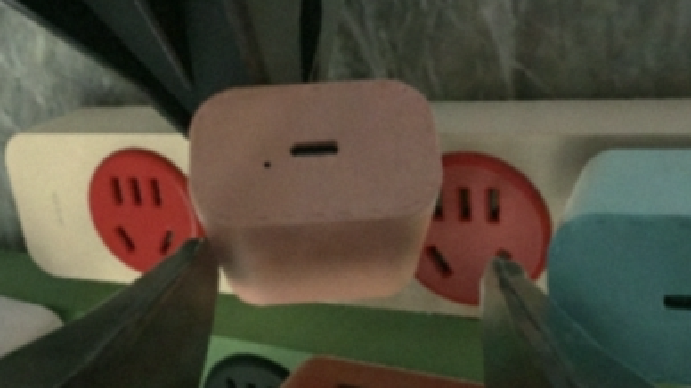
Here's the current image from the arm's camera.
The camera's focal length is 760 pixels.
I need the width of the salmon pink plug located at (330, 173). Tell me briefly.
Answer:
Probably around 0.041 m.
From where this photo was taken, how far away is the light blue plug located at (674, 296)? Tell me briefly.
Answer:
Around 0.114 m.
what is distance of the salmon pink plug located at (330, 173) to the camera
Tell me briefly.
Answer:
It's roughly 0.127 m from the lens.
